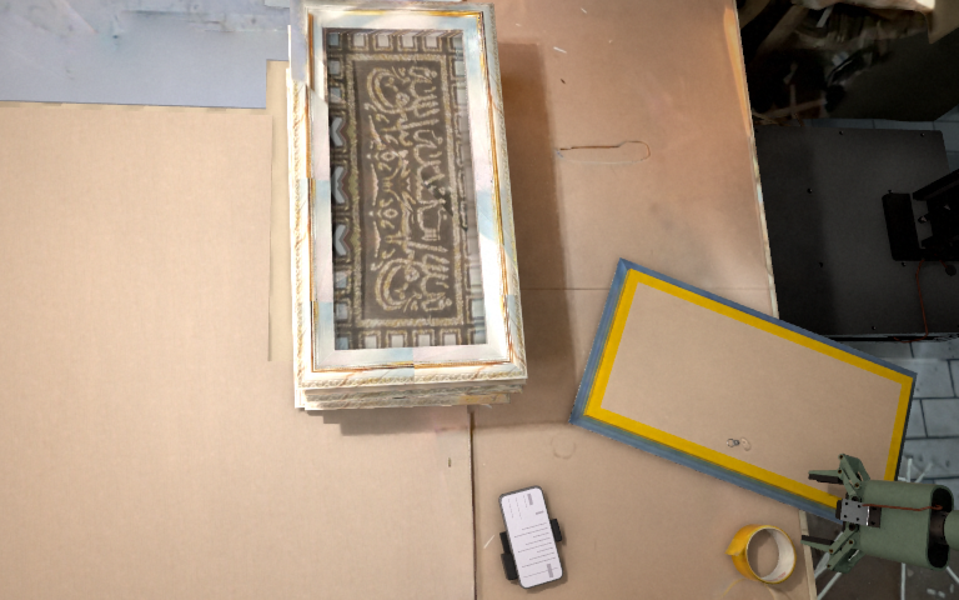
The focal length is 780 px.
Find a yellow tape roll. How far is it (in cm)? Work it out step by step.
Pixel: (741, 541)
Edges: (749, 578), (779, 527)
Apparent span = √((779 - 749)² + (578 - 527)²) = 59 px
Physical span ≈ 8.6 cm
Distance from the camera = focal length · physical span / apparent span = 780 · 8.6 / 59 = 113.7 cm
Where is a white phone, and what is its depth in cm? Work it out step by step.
Pixel: (525, 514)
Edges: (527, 487), (533, 587)
Apparent span = √((533 - 527)² + (587 - 487)²) = 100 px
Physical span ≈ 13.6 cm
Distance from the camera = focal length · physical span / apparent span = 780 · 13.6 / 100 = 106.1 cm
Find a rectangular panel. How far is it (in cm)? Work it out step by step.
Pixel: (737, 376)
Edges: (593, 340), (902, 455)
Apparent span = √((902 - 593)² + (455 - 340)²) = 330 px
Physical span ≈ 51.9 cm
Distance from the camera = focal length · physical span / apparent span = 780 · 51.9 / 330 = 122.7 cm
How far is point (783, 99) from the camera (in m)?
2.271
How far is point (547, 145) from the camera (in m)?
1.280
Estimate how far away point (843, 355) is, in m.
1.243
